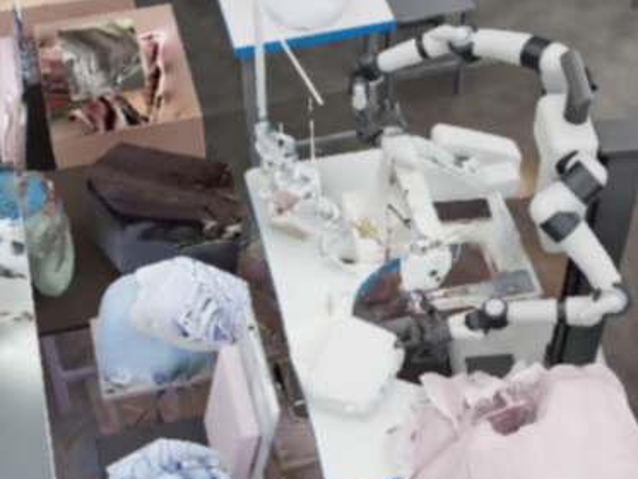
Is the gap between the camera and point (x=248, y=9) smaller than 6m?
[a] No
[b] Yes
Answer: b
Taking 5.1m as the threshold, is point (x=512, y=437) beyond it from the camera?
[a] No
[b] Yes
Answer: a
Give me the range from the camera to point (x=329, y=387).
[a] 1.75m
[b] 0.55m
[c] 3.11m
[d] 0.98m
Answer: c
How far is the white sewing machine located at (x=425, y=177) from where the picture was taken?
[a] 3.45m
[b] 7.08m
Answer: a
How much distance separates the camera from point (x=404, y=147)?
[a] 3.41m
[b] 1.67m
Answer: a
Say the depth of point (x=549, y=384).
[a] 1.56m
[b] 0.86m
[c] 2.82m
[d] 0.47m
Answer: c
Let me know the depth of point (x=443, y=437).
[a] 2.92m
[b] 5.30m
Answer: a
